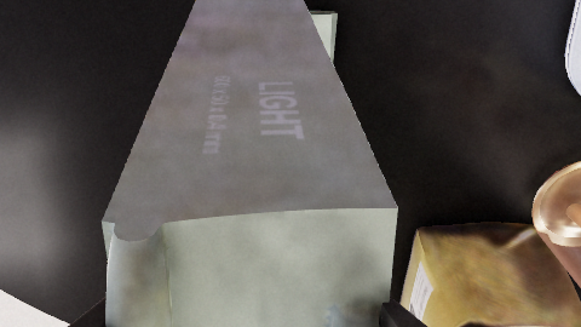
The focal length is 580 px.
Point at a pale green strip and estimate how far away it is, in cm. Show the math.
Location: (236, 320)
Opposite edges: (108, 201), (397, 220)
Size in pixels = sqrt((397 - 108)**2 + (220 - 201)**2) = 290 px
Physical size ~ 5.1 cm
Depth = focal length * physical size / size in pixels = 580 * 5.1 / 290 = 10.2 cm
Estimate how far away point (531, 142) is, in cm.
38.4
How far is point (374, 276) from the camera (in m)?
0.105
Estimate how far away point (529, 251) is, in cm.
38.9
